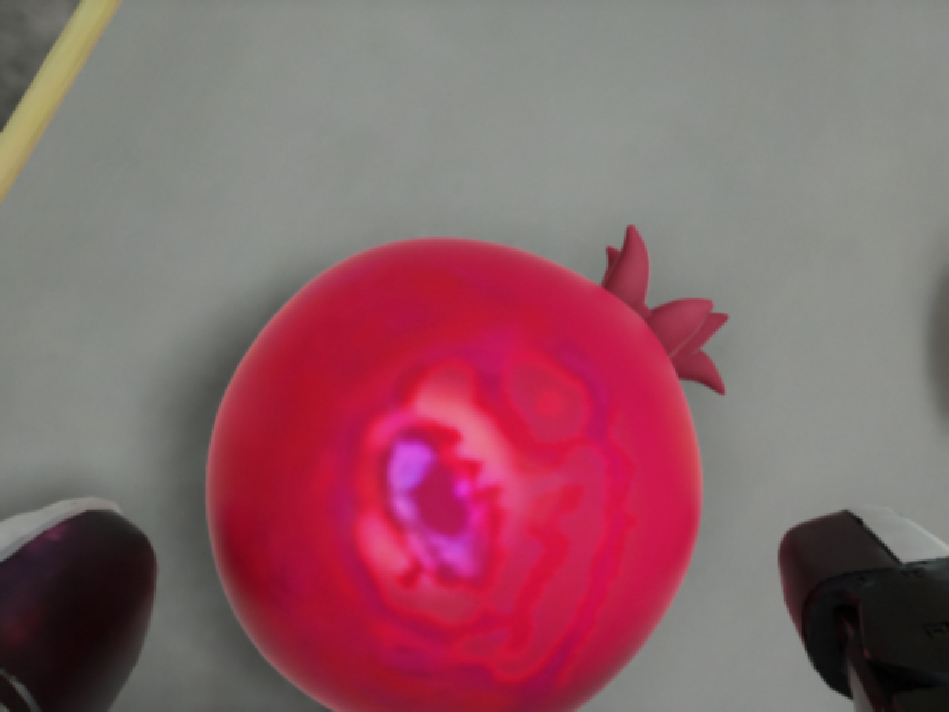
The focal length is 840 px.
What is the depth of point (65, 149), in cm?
16.0
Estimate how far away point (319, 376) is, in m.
0.105
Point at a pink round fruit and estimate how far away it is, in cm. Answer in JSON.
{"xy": [433, 390], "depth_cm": 10.0}
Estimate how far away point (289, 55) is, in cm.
16.8
